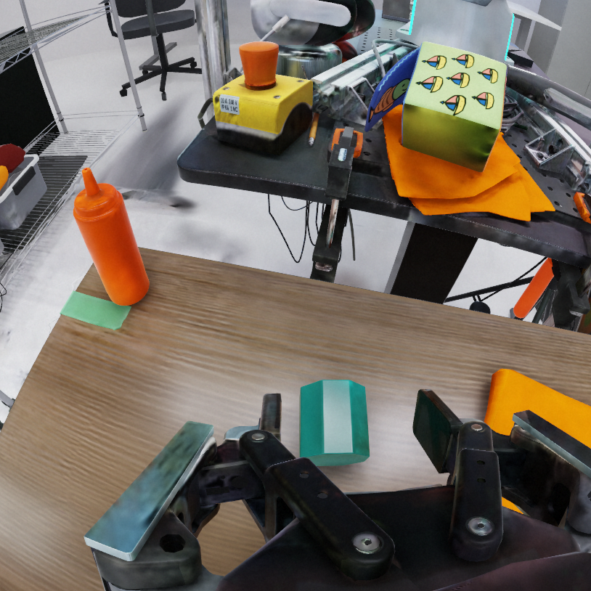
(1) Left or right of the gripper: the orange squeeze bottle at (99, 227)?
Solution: Left
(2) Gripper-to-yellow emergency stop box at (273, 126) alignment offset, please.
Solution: 4.0 centimetres to the left and 18.1 centimetres up
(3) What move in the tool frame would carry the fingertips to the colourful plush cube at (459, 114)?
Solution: 10.1 centimetres to the right, 17.3 centimetres up and 9.4 centimetres forward
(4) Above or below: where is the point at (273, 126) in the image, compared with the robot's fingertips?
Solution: Above
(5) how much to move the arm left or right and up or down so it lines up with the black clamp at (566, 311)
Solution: 25.7 centimetres to the right and 1.5 centimetres up
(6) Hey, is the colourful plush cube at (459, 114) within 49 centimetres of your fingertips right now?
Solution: Yes
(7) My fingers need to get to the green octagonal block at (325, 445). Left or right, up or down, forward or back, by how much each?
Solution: 0.8 centimetres to the left, 2.5 centimetres down and 0.8 centimetres forward
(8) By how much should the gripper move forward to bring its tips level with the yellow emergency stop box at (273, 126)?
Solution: 17.5 centimetres
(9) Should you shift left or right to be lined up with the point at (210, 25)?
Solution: Left
